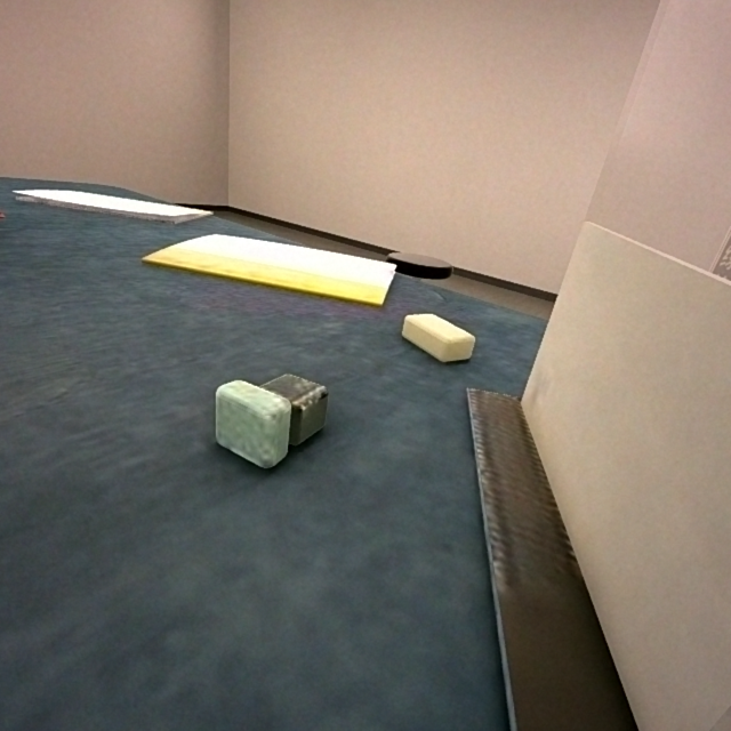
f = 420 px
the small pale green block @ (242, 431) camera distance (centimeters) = 14
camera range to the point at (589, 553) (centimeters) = 12
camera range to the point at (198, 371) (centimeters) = 20
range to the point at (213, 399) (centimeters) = 18
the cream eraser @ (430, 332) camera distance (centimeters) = 26
